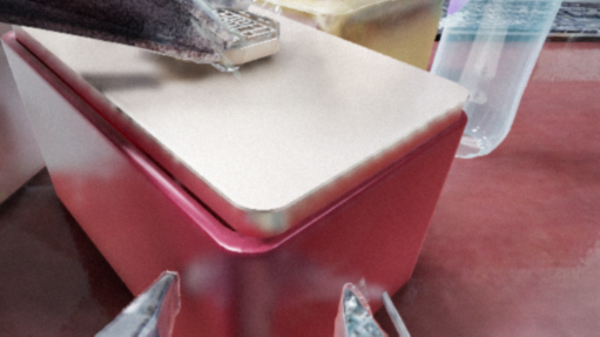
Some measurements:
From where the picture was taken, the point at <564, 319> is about 16.5 centimetres away.
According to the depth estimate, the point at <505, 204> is 22.2 centimetres from the camera.
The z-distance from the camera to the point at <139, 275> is 13.7 centimetres.
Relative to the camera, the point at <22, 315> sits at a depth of 14.9 centimetres.
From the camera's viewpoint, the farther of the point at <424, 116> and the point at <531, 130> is the point at <531, 130>.
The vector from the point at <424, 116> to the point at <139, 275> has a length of 10.5 centimetres.
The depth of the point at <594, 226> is 21.4 centimetres.
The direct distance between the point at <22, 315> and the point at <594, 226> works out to 26.6 centimetres.
